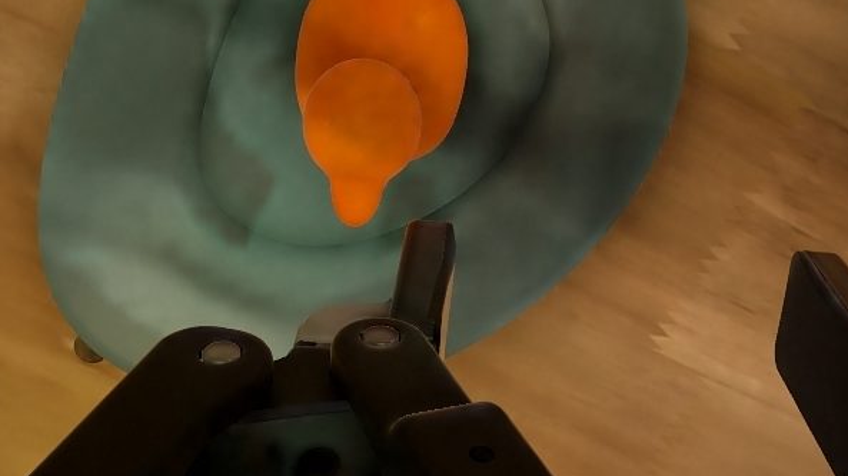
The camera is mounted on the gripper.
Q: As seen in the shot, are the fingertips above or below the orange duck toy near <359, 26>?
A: below
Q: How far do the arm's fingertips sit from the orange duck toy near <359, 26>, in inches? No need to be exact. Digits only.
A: 3
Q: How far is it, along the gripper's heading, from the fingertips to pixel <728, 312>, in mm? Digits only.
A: 73
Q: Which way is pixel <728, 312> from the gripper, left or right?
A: right
